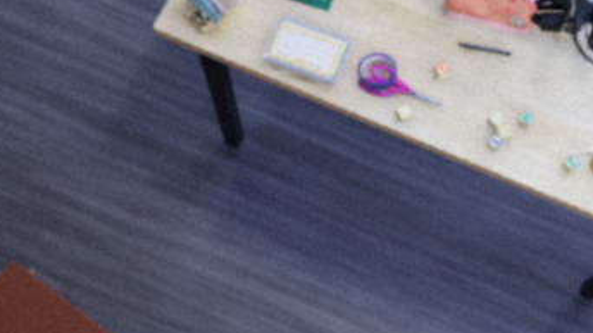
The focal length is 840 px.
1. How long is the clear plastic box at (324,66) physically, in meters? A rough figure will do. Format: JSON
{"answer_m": 0.2}
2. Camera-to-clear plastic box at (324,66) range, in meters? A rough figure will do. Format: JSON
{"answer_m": 2.0}
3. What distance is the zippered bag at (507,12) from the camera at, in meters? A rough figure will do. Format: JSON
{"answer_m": 2.0}
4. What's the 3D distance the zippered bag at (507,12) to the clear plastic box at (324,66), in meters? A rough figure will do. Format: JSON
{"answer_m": 0.5}
